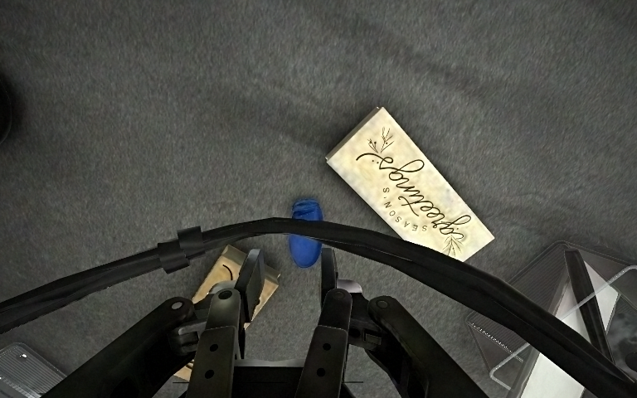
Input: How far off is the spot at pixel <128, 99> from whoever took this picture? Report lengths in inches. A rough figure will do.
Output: 7 in
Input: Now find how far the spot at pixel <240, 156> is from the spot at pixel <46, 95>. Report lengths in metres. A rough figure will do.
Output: 0.14 m
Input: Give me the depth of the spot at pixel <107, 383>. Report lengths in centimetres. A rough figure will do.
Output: 8 cm
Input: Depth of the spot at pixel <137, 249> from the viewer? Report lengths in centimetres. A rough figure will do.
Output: 23 cm
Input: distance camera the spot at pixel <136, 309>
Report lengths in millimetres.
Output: 250 mm
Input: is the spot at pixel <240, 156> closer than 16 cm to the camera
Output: No
